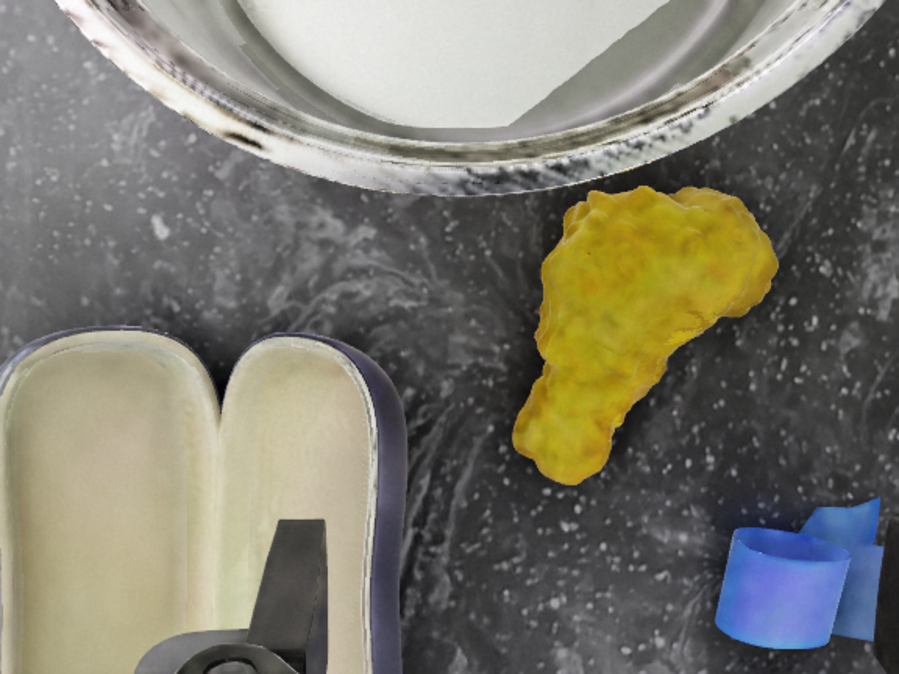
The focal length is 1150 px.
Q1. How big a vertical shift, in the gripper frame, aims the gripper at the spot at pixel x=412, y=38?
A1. 2.8 inches up

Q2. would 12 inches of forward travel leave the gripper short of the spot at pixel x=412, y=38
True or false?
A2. false

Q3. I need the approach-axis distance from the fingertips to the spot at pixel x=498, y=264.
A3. 5.2 inches

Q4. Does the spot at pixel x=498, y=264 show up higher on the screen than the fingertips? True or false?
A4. true

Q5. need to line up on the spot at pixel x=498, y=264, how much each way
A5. 0.1 inches to the left; 0.6 inches up

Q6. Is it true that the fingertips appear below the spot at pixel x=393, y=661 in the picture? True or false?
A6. false

